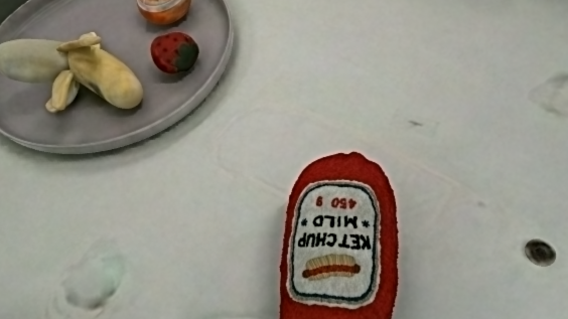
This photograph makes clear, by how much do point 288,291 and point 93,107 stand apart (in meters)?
0.285

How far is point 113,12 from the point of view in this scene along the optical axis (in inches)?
19.21

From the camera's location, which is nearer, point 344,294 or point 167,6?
point 344,294

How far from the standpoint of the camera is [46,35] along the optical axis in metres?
0.476

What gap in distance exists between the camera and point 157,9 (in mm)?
442

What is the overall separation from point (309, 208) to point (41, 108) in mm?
315

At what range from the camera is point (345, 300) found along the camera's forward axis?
0.723ft

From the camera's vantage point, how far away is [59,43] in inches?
15.14

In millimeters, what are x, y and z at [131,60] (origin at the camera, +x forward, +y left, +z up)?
(439, 161, 101)

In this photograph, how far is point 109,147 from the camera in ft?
1.217

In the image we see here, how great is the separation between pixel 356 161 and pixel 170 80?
0.233m

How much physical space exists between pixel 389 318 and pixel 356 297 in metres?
0.031

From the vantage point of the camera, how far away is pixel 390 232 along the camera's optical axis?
0.838ft

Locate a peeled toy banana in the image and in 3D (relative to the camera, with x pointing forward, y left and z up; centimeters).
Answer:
[16, 58], at (36.2, 23.3, 8.6)

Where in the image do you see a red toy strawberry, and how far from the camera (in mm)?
(168, 50), 397 mm

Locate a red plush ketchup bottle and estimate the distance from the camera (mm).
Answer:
(346, 274), 227 mm

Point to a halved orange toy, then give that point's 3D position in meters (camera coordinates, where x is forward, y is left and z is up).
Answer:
(163, 5), at (0.440, 0.125, 0.157)

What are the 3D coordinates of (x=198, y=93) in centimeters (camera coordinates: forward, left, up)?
(38.6, 7.9, 5.9)

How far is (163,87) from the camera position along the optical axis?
414mm

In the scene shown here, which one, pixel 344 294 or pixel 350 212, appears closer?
pixel 344 294

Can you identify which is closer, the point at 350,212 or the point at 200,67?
the point at 350,212
